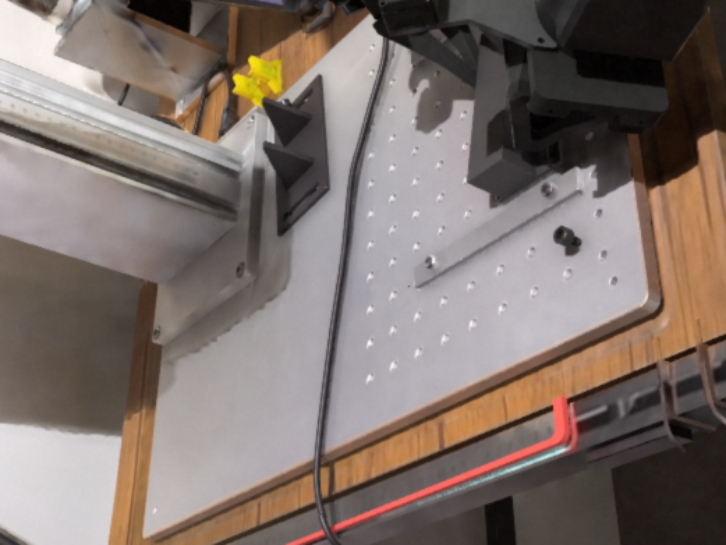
- Given 50 in, is the silver column at x=29, y=184 nearer the camera than that?
= Yes.
- Judging from the image, how far is the black usb cable at x=339, y=287 from the point at x=344, y=364, in inches? Number only.
= 2.3
- What's the distance from my viewpoint to the black finned fixture plate at x=308, y=167, in inches? Number only.
= 33.7
- Along the optical axis, what's the offset from the black usb cable at x=339, y=287 to the point at x=163, y=154, in inches? Number only.
= 5.4
